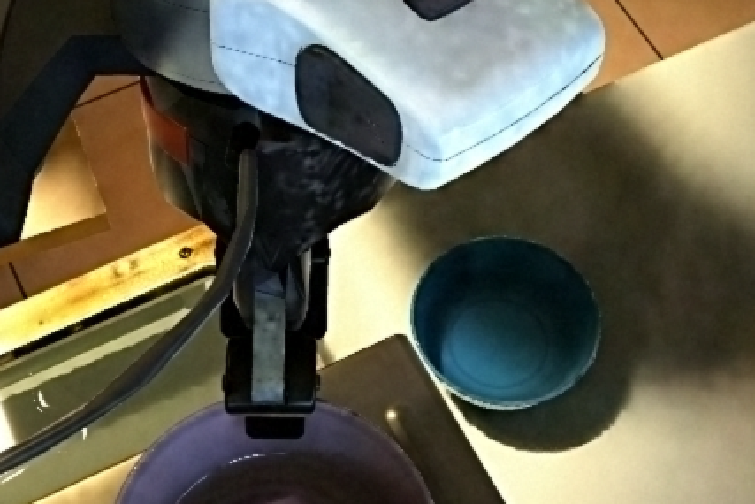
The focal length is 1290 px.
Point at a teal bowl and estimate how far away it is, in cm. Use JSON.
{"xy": [497, 313], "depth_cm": 82.9}
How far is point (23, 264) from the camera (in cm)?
192.3
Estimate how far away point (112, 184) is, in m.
1.983
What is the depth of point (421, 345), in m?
0.782
